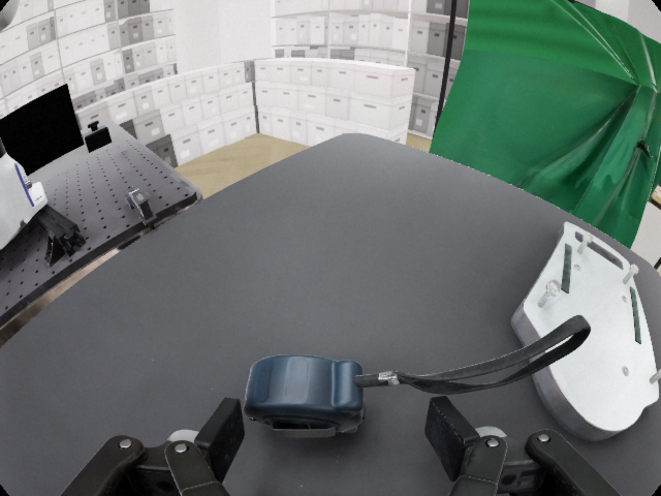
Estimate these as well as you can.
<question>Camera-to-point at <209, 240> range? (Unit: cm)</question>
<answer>27.2</answer>
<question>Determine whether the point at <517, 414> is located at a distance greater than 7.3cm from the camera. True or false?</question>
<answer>True.</answer>
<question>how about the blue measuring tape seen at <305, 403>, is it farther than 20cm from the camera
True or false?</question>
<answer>False.</answer>
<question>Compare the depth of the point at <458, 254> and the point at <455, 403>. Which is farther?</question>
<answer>point at <458, 254></answer>
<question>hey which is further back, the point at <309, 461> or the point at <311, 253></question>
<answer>point at <311, 253></answer>
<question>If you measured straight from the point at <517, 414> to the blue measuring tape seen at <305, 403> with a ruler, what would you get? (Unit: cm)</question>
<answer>15.7</answer>
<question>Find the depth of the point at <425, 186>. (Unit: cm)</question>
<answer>36.7</answer>
